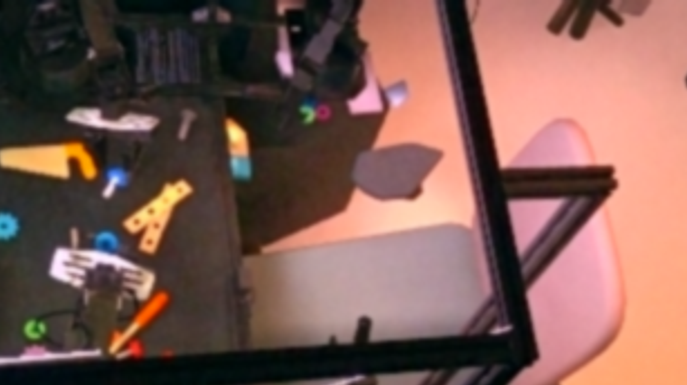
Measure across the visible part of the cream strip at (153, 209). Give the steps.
Real size ≈ 14.9 cm
Endpoints: (127, 228), (187, 185)
Size in the image = √((187 - 127)² + (228 - 185)²) = 74 px
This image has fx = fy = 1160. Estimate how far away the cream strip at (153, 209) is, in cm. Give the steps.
Depth = focal length · real size / size in the image = 1160 · 14.9 / 74 = 233.6 cm
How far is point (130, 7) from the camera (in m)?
2.438
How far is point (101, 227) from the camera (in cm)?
220.5
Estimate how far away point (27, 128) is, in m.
2.243
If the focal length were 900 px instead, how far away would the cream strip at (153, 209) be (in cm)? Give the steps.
Depth = focal length · real size / size in the image = 900 · 14.9 / 74 = 181.2 cm
